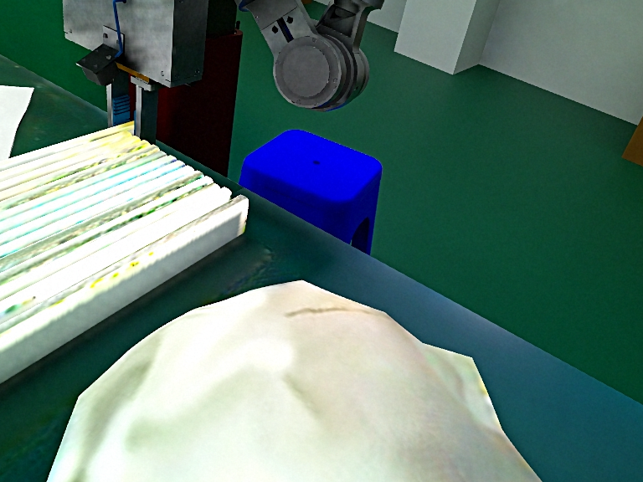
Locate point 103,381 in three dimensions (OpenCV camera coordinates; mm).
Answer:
(-144, 93, 398)

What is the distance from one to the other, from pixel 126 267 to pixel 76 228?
0.06 metres

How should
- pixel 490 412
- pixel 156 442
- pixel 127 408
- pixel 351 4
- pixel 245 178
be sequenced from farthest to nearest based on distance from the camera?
pixel 245 178, pixel 351 4, pixel 490 412, pixel 127 408, pixel 156 442

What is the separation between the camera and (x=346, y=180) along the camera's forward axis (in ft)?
4.56

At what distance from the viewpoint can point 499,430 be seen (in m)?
0.42

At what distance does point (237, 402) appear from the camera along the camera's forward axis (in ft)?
1.22

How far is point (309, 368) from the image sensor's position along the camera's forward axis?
412mm

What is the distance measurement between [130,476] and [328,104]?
1.163ft

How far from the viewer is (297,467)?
345 mm

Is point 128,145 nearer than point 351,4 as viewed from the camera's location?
No

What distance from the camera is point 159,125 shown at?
2.779ft

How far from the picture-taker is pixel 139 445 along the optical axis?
0.34m

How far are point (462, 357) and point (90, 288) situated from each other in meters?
0.29

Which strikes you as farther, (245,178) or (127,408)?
(245,178)

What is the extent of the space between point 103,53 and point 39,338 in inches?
11.51

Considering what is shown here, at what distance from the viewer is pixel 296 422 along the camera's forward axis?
37.6 cm

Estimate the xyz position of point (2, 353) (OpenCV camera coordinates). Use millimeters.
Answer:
(-200, 71, 378)
